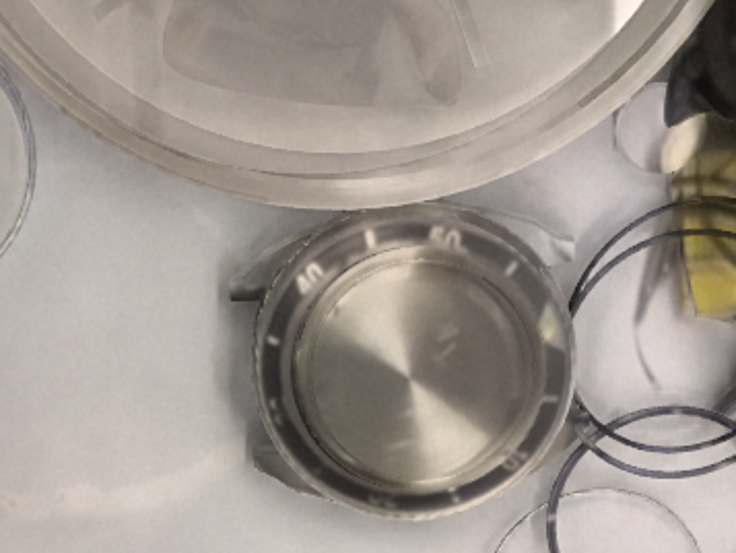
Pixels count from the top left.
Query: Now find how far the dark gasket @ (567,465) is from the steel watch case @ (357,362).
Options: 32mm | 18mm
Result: 32mm
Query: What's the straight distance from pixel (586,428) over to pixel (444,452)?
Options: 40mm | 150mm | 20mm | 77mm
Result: 20mm
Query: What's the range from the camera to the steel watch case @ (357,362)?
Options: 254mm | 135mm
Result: 135mm
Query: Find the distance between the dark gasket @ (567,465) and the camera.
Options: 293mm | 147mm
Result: 147mm
